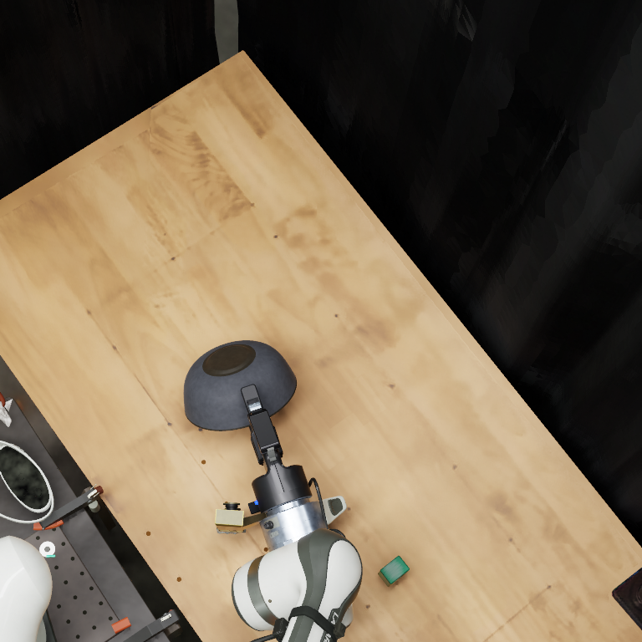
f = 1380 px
the green block at (394, 572) range from camera: 6.5 feet.
viewer distance to the point at (454, 603): 6.6 feet.
distance from camera to the point at (332, 128): 7.6 feet.
estimated depth of the point at (255, 114): 7.3 feet.
3D distance between the green block at (394, 572) and the point at (454, 603): 0.4 feet.
camera range to the point at (230, 147): 7.2 feet.
